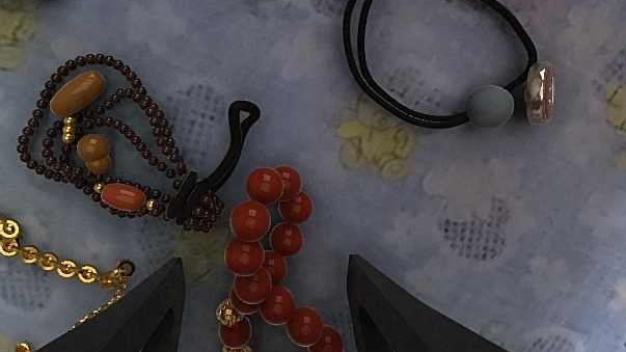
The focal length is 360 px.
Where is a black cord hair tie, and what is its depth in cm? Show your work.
Location: (540, 78)
Edge pixels: (343, 38), (521, 24)
Size in pixels = √((521 - 343)² + (38 - 24)²) = 179 px
True size ≈ 5.1 cm
Distance from the camera = focal length · true size / size in pixels = 360 · 5.1 / 179 = 10.3 cm
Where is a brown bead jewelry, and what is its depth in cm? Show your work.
Location: (193, 212)
Edge pixels: (110, 213), (149, 95)
Size in pixels = √((149 - 110)² + (213 - 95)²) = 124 px
True size ≈ 3.7 cm
Distance from the camera = focal length · true size / size in pixels = 360 · 3.7 / 124 = 10.7 cm
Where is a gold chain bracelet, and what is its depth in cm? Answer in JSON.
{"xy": [86, 272], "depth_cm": 11.8}
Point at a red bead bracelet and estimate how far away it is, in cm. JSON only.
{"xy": [246, 253], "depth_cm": 9.1}
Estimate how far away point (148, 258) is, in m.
0.119
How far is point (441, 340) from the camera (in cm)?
6.2
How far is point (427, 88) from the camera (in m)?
0.110
